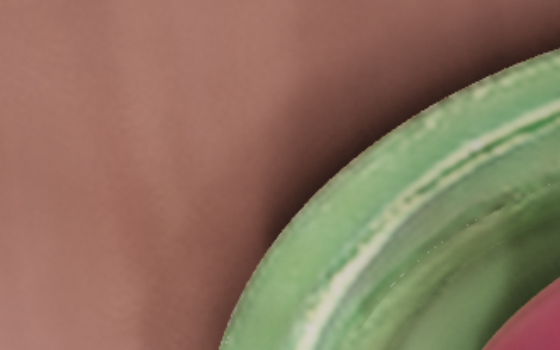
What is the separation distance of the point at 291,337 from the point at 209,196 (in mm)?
32

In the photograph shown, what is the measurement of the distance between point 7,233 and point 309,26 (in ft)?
0.235

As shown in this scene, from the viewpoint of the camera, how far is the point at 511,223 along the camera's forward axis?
210 mm

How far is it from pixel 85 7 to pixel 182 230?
0.046 meters

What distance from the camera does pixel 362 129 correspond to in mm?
215

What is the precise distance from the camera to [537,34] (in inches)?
8.36

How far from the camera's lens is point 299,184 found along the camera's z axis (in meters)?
0.216

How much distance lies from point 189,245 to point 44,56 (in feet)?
0.149

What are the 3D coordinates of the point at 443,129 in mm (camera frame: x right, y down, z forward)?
(29, -8, 199)

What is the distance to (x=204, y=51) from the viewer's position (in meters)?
0.212

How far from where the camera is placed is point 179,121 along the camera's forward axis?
8.43 inches

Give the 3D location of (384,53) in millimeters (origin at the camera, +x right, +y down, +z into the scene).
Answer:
(20, -23, 213)

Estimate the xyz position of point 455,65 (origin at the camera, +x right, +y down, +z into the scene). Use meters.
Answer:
(0.034, -0.021, 0.213)

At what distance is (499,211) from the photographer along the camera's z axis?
205mm

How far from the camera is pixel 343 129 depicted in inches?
8.44

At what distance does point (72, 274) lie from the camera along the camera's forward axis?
218 millimetres
